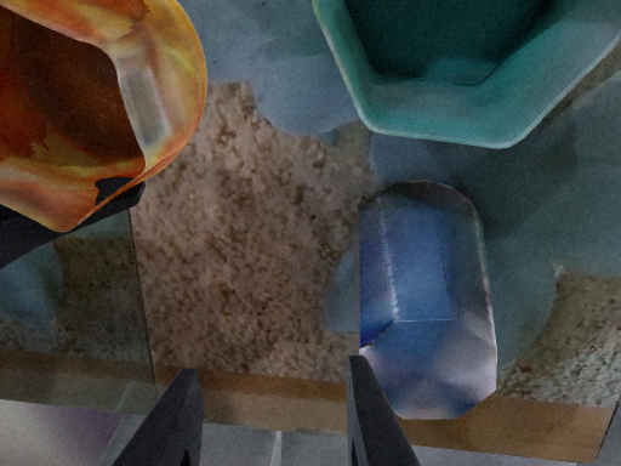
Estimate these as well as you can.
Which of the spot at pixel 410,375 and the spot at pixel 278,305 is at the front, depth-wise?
spot at pixel 410,375
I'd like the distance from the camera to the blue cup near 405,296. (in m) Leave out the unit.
0.247
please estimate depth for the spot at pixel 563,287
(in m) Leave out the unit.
0.353
